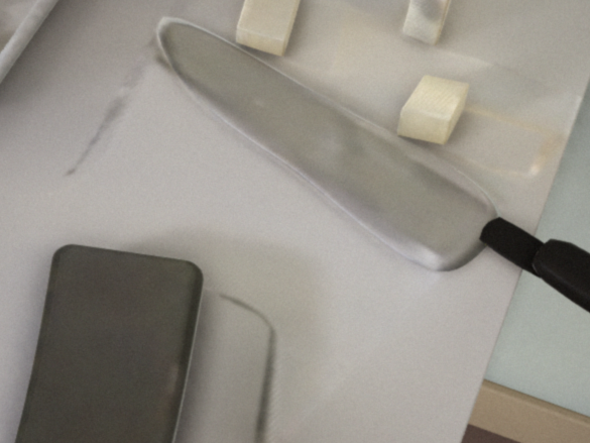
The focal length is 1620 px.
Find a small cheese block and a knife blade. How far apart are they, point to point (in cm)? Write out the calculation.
Small cheese block: pixel (278, 16), depth ≈ 84.7 cm
Knife blade: pixel (450, 209), depth ≈ 80.2 cm
Offset in the image plane ≈ 13.4 cm
Depth offset = 84.7 − 80.2 = 4.5 cm
Distance = √(offset in the image plane² + depth offset²) = √(13.4² + 4.5²) = 14.1 cm
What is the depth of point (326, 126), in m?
0.823
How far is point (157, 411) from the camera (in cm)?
70.8
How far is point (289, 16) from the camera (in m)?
0.848
